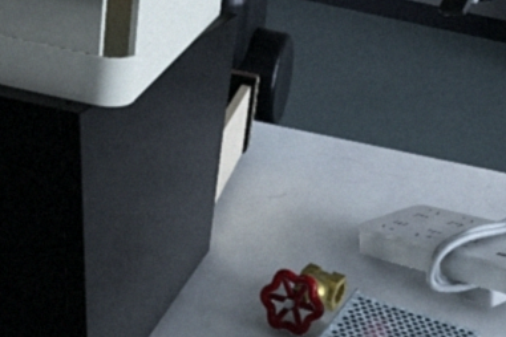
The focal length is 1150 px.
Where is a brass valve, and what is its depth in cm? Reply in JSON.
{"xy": [327, 288], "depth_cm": 89.7}
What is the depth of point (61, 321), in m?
0.697
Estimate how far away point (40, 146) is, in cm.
65.2
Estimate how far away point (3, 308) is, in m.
0.698
